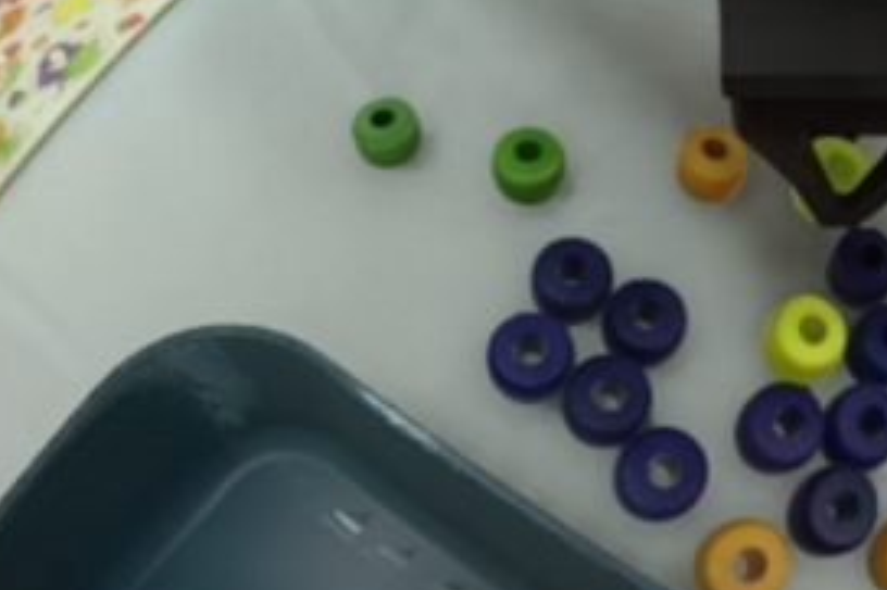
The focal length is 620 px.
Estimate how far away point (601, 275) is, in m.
0.191
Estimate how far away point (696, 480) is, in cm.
14.9
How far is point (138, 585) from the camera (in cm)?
17.8
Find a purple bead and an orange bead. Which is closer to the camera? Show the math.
Purple bead: at (539, 386), depth ≈ 17.7 cm
Orange bead: at (764, 549), depth ≈ 13.2 cm
Comparison: 13.2 < 17.7
Closer: orange bead
